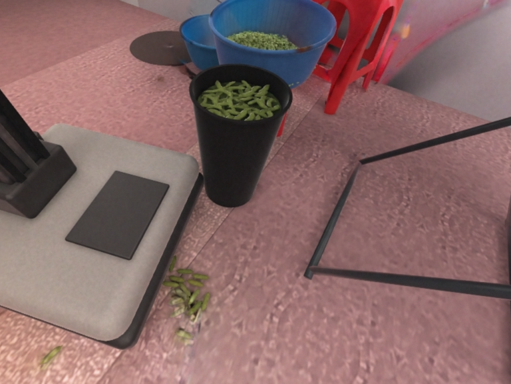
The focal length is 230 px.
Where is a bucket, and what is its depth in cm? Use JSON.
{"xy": [235, 161], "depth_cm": 58.7}
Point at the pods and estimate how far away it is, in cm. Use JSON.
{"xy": [183, 293], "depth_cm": 62.4}
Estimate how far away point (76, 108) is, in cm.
105.4
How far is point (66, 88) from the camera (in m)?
1.136
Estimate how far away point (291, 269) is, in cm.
68.9
